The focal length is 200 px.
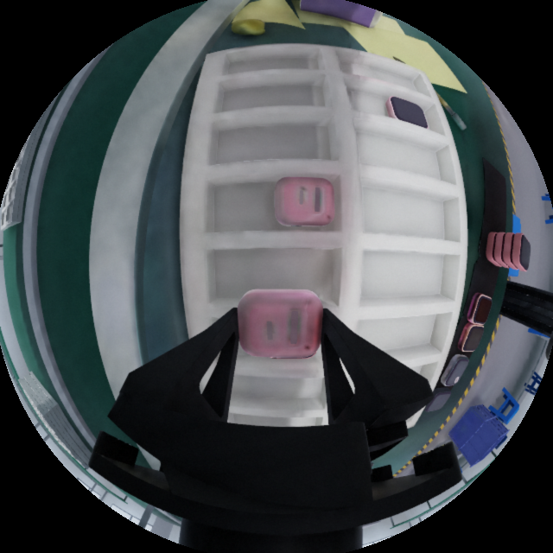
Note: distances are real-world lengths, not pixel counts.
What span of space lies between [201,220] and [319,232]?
9.7cm

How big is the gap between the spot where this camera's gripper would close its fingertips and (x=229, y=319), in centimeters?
3.4

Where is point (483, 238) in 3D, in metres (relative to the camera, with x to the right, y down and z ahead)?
(0.286, -0.053, 0.159)

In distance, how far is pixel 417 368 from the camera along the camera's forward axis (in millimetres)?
189

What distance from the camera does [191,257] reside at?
158 mm

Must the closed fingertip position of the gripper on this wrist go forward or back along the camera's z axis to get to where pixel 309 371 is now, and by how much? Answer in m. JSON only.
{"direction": "forward", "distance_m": 0.051}

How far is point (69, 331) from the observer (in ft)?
0.706

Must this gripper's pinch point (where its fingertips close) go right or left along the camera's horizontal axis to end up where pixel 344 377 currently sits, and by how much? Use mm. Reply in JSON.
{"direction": "right", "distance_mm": 33}

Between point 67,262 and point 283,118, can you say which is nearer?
point 283,118

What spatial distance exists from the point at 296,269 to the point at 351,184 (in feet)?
0.287

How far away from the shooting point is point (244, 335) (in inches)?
4.38

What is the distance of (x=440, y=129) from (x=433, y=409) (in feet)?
1.278

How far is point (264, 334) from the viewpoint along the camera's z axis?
110 millimetres

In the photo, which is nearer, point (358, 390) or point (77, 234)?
point (358, 390)

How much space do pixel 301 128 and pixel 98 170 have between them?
0.916 feet

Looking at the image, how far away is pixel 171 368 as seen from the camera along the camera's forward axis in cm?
5.2

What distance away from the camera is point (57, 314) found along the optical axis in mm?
212

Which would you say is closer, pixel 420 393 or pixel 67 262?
pixel 420 393

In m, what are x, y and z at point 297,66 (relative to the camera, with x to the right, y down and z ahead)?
(0.025, -0.248, 0.134)

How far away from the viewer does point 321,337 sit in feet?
0.358

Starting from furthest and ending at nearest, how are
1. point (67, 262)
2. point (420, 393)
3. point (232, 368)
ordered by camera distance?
point (67, 262)
point (232, 368)
point (420, 393)

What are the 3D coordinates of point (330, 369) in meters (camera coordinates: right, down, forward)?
(0.028, 0.049, 0.093)

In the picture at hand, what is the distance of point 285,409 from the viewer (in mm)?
180

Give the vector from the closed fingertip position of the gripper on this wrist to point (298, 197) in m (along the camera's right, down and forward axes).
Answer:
(0.016, -0.087, 0.032)

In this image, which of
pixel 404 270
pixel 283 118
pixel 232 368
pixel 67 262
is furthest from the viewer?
pixel 67 262

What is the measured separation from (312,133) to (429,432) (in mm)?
543
